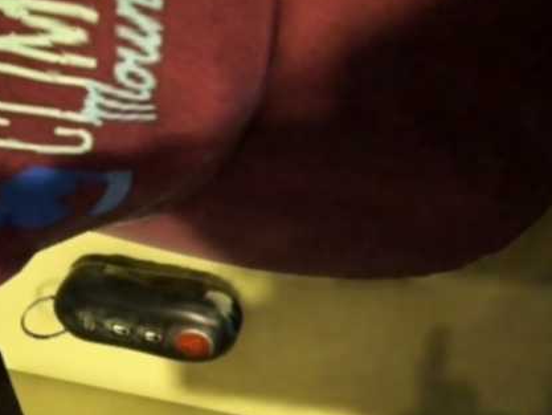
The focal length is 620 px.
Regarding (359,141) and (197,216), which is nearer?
(359,141)

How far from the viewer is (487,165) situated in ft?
0.457

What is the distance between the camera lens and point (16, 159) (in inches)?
4.74

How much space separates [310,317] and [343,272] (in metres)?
0.040

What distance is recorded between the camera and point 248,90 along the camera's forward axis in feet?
0.397

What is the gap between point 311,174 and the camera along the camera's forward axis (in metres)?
0.144

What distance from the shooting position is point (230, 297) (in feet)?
0.702

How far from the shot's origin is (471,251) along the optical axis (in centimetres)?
16.4

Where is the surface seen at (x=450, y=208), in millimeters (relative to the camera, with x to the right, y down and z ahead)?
(42, 0, 149)

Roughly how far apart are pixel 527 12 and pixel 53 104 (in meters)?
0.092

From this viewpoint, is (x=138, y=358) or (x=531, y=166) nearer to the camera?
(x=531, y=166)

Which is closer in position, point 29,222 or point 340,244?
point 29,222

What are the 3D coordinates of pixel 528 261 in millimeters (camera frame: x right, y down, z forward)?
(77, 17, 193)

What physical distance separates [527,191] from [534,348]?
0.298 ft

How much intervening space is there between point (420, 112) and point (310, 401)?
15.6cm

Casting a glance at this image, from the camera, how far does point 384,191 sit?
0.480 feet

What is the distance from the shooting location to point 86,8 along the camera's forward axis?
0.102 meters
